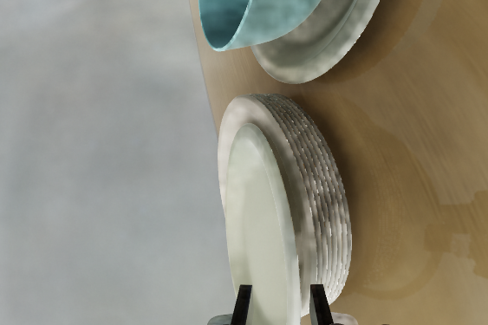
the plate at (x=273, y=240) lateral position vs fingertips (mm; count right as positive): -5
the point at (x=133, y=263) lateral side relative to the gripper: left
camera depth of the plate at (x=273, y=240) (mm): 205
